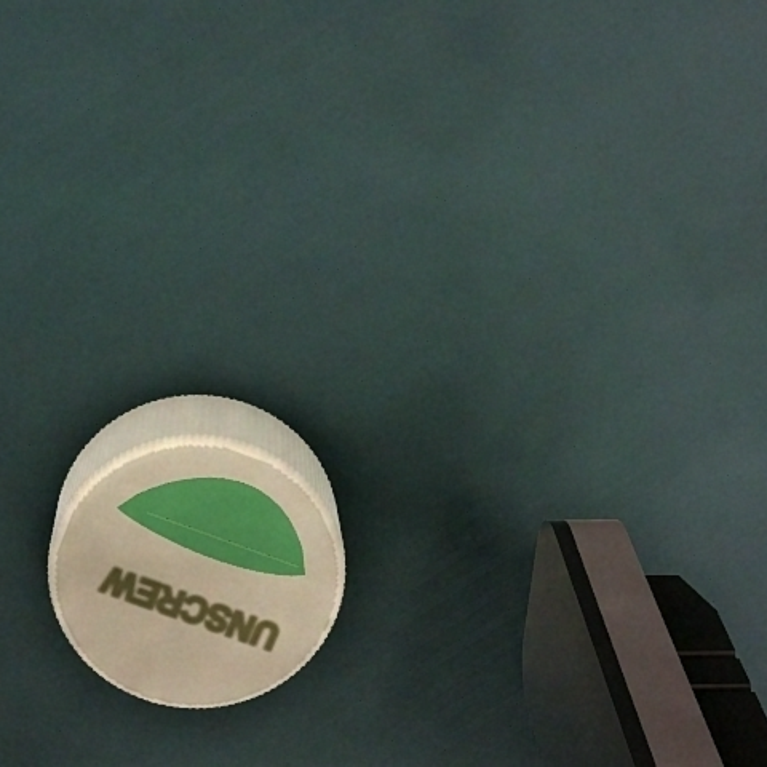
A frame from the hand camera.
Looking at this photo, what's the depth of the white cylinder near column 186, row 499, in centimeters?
15.0 cm
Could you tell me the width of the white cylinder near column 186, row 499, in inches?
1.2 in
